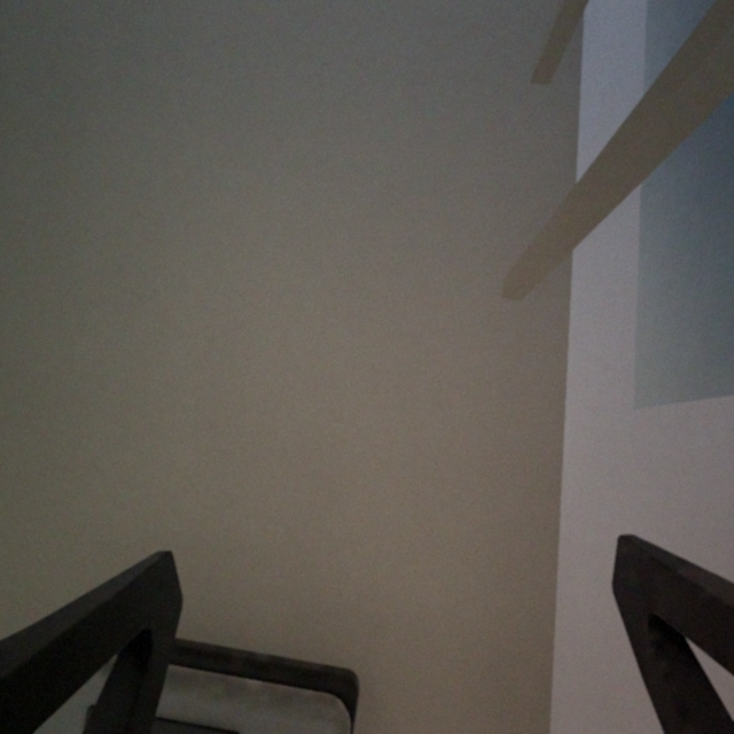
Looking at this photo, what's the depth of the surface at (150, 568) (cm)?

10.1 centimeters

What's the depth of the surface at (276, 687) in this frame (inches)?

29.6 inches

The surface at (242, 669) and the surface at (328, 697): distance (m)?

0.137 meters

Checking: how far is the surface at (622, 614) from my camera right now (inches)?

4.2 inches

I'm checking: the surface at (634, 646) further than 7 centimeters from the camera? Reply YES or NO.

YES

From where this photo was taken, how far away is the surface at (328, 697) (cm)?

74.7 centimeters

